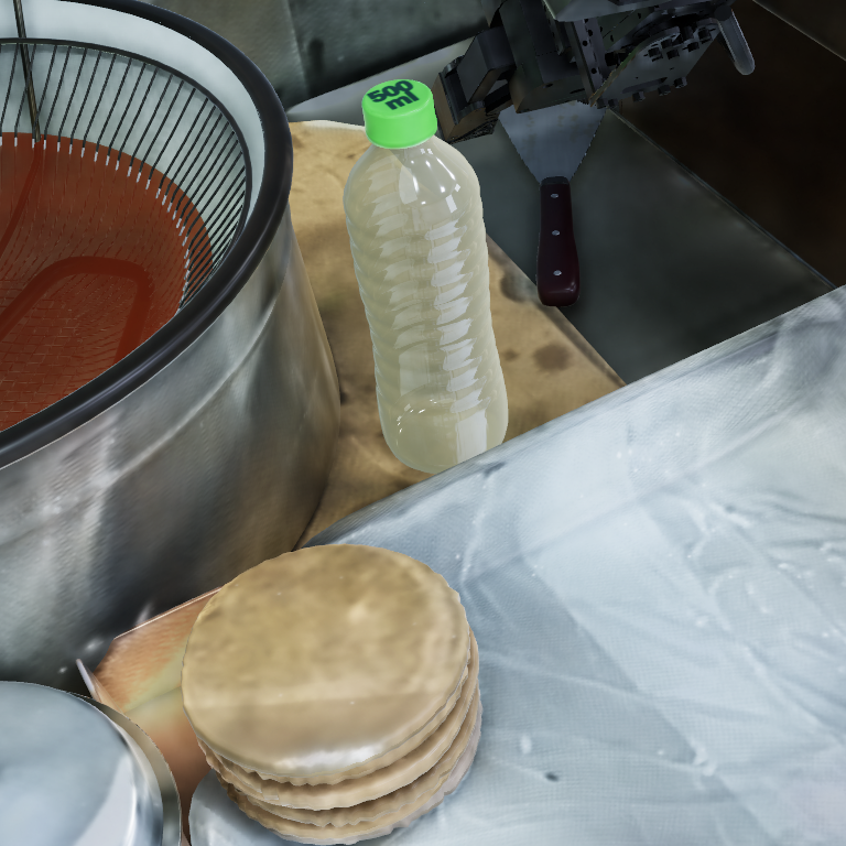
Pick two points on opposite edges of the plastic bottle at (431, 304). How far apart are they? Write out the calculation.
Physical size ≈ 5.7 cm
Edges: (365, 314), (490, 296)
Size in pixels = √((490 − 365)² + (314 − 296)²) = 126 px
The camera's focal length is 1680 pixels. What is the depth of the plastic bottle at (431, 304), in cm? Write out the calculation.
Depth = focal length × physical size / size in pixels = 1680 × 5.7 / 126 = 76.0 cm
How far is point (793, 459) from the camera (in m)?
0.798
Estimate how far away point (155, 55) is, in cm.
87.1
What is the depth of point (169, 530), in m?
0.712
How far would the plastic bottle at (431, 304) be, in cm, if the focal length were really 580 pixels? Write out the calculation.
Depth = focal length × physical size / size in pixels = 580 × 5.7 / 126 = 26.2 cm
